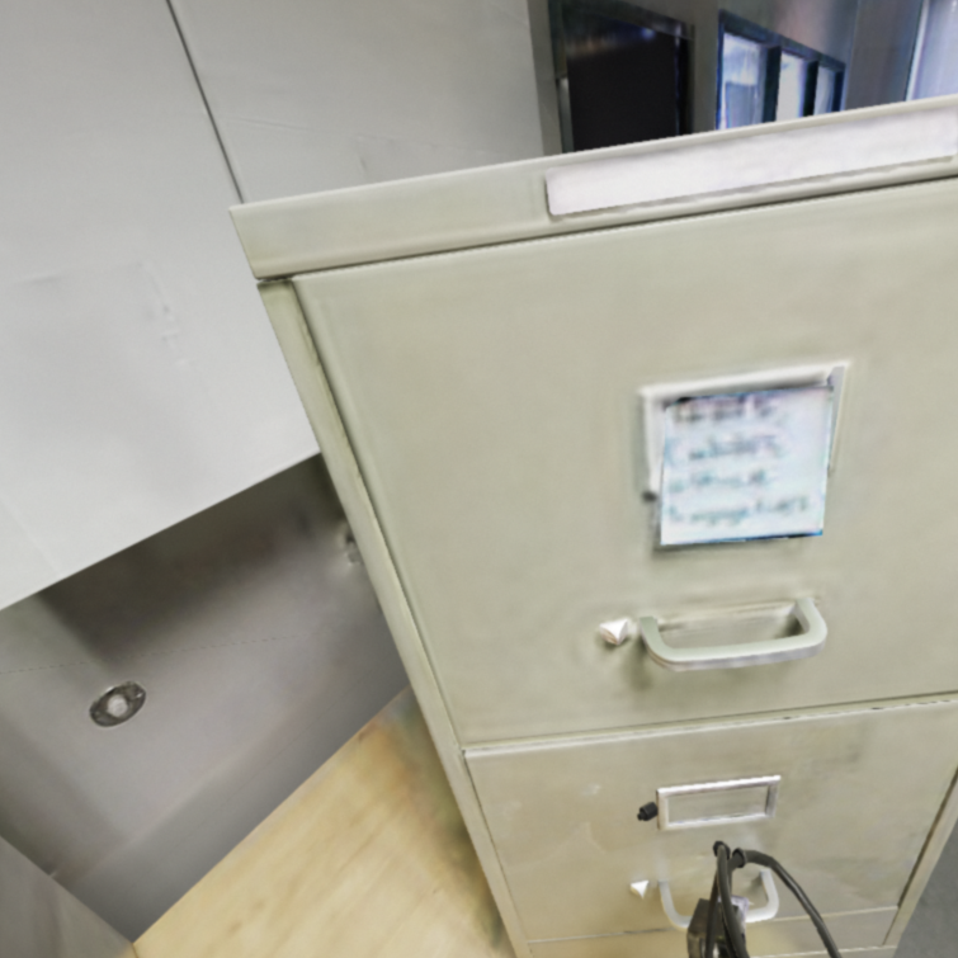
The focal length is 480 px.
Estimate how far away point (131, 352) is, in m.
0.522
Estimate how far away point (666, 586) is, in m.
0.259
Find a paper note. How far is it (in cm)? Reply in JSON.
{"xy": [745, 444], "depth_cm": 21.7}
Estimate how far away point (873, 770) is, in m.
0.348
